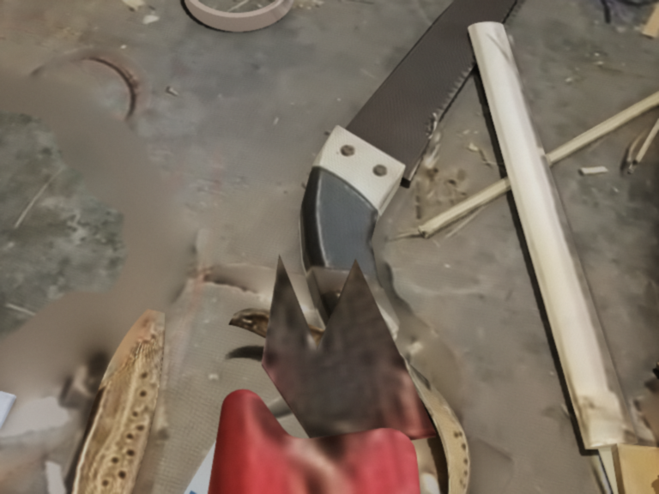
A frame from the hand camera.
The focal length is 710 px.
Give me the range from the camera to the long pale slat at <522, 143>. Report lengths in inches. Roughly is fine. Number only. -> 19
how far away is the tan perforated strip at <462, 454> from the thin beige strip at <622, 119>
Report lengths in inches. Roughly is fine. Number only. -> 11
Identify the one closer to the camera: the red snips at <374, 425> or the tan perforated strip at <462, 454>. -> red snips
